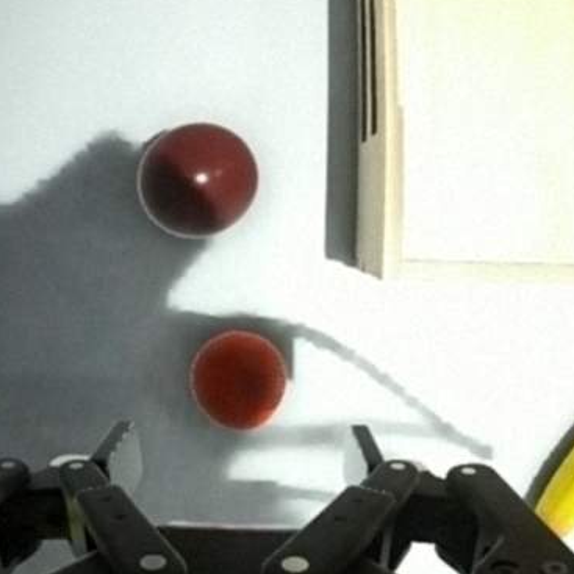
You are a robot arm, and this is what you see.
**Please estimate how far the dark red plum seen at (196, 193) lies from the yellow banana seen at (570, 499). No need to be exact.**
roughly 0.27 meters

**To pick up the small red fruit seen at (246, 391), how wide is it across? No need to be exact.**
Around 0.04 meters across.

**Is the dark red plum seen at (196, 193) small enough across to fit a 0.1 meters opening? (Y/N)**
Y.

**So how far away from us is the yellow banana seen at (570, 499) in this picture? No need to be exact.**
0.24 meters, roughly.

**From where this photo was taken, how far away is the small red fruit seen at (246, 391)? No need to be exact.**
It's roughly 0.22 meters from the lens.

